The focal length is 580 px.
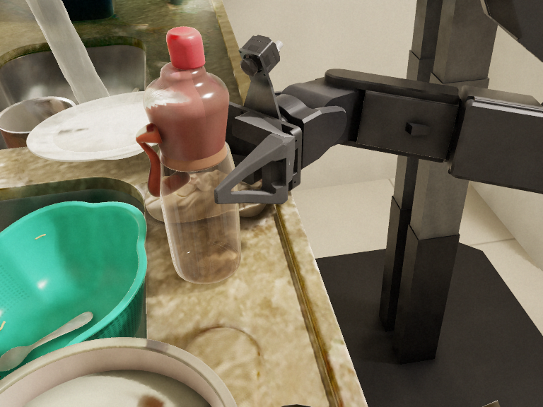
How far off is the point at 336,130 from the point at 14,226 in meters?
0.41

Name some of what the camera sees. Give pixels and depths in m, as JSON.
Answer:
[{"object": "red-capped bottle", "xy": [174, 117], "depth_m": 0.454}, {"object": "steel spoon", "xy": [6, 359], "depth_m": 0.647}]

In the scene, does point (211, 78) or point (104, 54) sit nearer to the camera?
point (211, 78)

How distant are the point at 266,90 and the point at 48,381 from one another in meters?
0.31

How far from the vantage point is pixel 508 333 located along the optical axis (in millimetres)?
1313

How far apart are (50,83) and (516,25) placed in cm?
91.0

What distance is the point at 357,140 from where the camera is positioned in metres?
0.66

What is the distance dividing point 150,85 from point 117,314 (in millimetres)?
218

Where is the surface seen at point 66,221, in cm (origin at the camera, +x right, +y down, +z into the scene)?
(-25.8, 2.3, 72.8)

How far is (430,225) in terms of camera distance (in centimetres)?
103.2

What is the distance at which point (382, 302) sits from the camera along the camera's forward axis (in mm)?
1319

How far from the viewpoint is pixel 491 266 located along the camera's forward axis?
1490 millimetres

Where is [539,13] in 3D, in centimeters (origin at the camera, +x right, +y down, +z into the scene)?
(25.7, -18.2, 55.5)

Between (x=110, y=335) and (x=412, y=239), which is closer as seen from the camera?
(x=110, y=335)

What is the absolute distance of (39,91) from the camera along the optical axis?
3.804ft

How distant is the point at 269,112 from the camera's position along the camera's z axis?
1.826 ft

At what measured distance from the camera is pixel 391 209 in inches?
46.25

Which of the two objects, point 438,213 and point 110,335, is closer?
point 110,335
